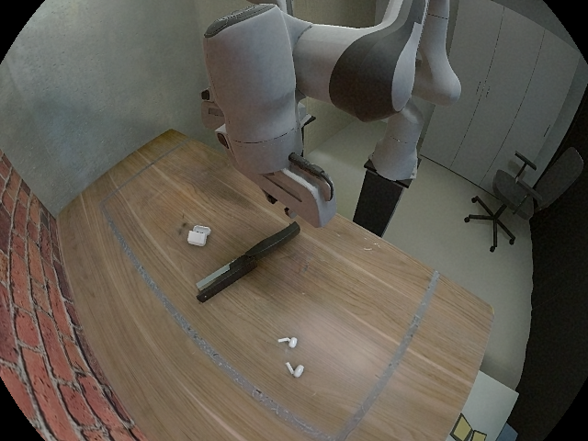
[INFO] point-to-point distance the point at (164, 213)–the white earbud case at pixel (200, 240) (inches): 7.8
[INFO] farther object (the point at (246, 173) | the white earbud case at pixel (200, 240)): white earbud case at pixel (200, 240)
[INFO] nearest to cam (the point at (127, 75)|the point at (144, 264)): point at (144, 264)
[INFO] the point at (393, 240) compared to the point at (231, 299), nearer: point at (231, 299)
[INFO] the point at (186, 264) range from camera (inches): 20.5
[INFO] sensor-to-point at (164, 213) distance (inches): 24.7
